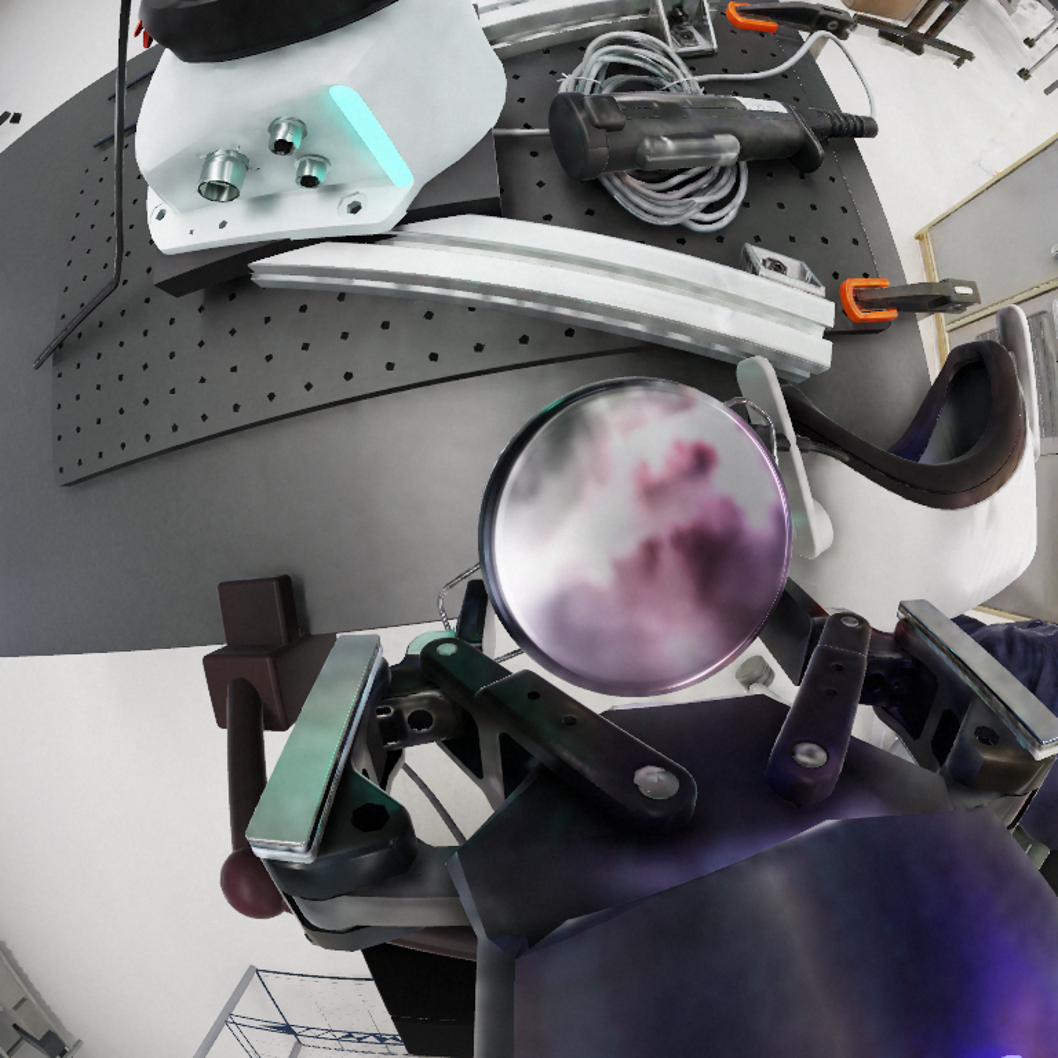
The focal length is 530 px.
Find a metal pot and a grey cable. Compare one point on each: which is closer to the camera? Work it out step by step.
Metal pot: at (661, 500), depth ~ 12.9 cm
Grey cable: at (671, 214), depth ~ 25.6 cm
Compare the depths: 12.9 < 25.6
Answer: metal pot
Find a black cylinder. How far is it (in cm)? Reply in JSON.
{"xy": [609, 127], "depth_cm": 20.9}
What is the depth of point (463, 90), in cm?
18.8
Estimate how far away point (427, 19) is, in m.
0.139
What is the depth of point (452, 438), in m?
0.295
